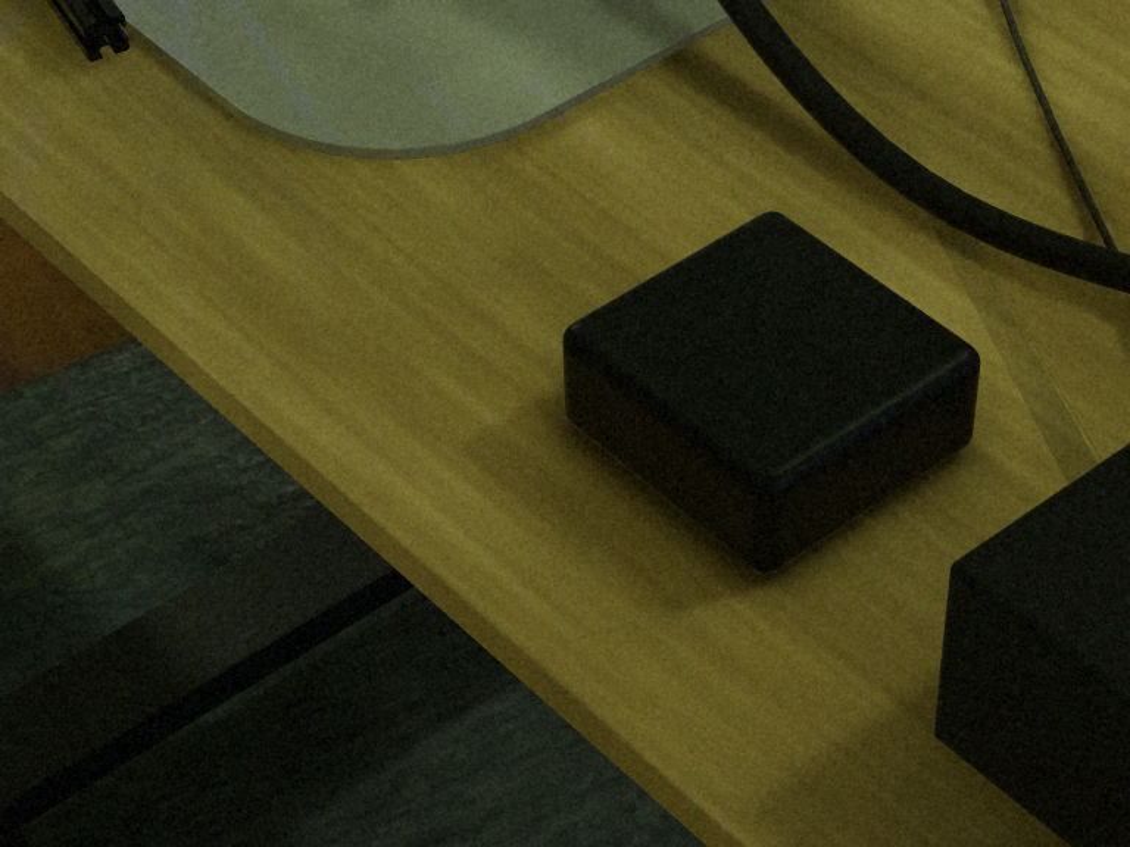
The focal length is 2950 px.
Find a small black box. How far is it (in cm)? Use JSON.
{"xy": [830, 378], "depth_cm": 110.2}
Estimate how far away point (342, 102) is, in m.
1.305
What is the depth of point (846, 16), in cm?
135.5
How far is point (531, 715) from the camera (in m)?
2.027
